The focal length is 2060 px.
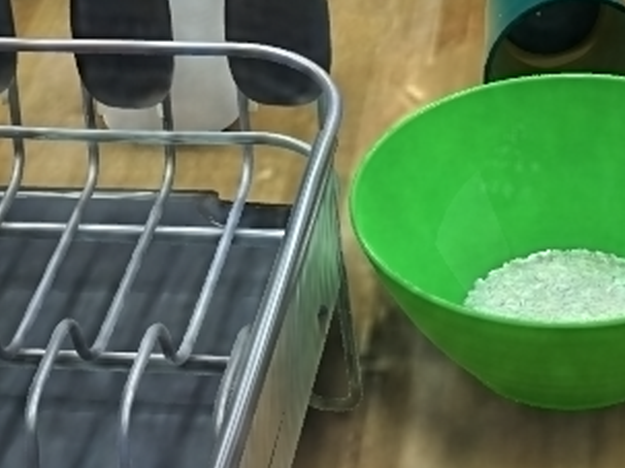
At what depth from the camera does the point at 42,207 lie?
849 mm

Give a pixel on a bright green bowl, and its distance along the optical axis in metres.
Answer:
(595, 180), 0.810 metres

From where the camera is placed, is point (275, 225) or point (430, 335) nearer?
point (430, 335)

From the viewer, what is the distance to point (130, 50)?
749 millimetres

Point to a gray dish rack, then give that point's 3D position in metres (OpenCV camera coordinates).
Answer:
(85,384), at (-0.081, 0.054, 0.743)

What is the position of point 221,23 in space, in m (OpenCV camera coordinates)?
(-0.039, -0.091, 0.890)

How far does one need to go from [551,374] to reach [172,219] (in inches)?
7.64

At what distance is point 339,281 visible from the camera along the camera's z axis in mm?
722

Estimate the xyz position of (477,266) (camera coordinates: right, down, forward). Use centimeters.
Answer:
(6.4, 1.3, 80.4)

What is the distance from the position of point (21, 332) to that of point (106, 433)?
0.154 ft

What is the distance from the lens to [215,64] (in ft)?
2.94

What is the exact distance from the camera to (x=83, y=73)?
784 millimetres

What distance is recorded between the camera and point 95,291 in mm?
793

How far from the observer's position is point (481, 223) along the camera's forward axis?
80.8 centimetres

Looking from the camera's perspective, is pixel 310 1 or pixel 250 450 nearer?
pixel 250 450

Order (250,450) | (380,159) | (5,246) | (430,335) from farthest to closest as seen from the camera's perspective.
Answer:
(5,246) > (380,159) > (430,335) > (250,450)

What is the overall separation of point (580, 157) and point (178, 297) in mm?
168

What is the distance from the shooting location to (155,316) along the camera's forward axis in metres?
0.78

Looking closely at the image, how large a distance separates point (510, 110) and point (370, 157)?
7.0cm
